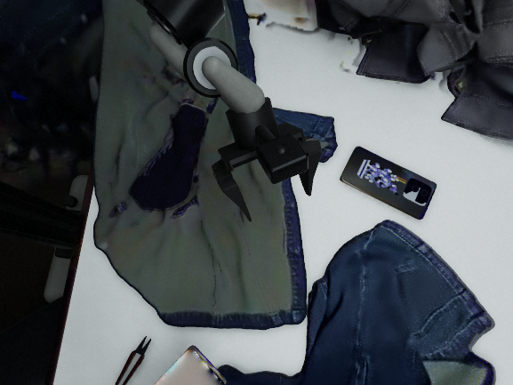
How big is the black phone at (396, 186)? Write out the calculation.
True size ≈ 16.3 cm
Endpoints: (347, 162), (430, 203)
Apparent size = √((430 − 347)² + (203 − 162)²) = 93 px
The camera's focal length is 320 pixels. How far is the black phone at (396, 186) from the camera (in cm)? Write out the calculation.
Depth = focal length × true size ÷ apparent size = 320 × 16.3 ÷ 93 = 56.1 cm
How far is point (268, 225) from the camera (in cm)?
55.5
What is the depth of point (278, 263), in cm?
54.0
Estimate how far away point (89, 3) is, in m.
0.903
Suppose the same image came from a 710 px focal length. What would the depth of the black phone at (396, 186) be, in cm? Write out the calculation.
Depth = focal length × true size ÷ apparent size = 710 × 16.3 ÷ 93 = 124.4 cm
